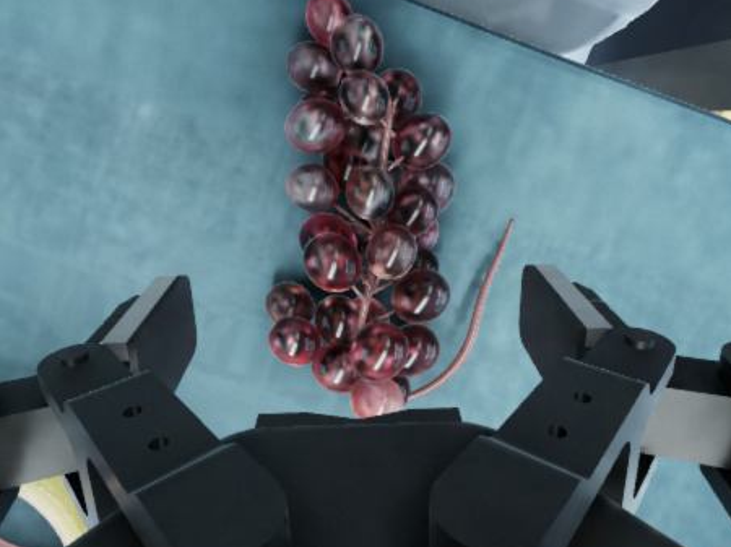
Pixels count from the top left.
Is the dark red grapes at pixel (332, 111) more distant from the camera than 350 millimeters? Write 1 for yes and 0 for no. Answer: 0
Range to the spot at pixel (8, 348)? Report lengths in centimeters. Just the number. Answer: 24.1
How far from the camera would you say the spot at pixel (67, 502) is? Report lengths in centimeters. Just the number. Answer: 20.5
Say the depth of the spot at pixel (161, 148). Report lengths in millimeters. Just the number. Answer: 219
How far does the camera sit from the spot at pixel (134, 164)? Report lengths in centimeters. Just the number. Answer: 22.1
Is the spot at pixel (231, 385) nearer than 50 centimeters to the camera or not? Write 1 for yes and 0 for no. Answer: 1
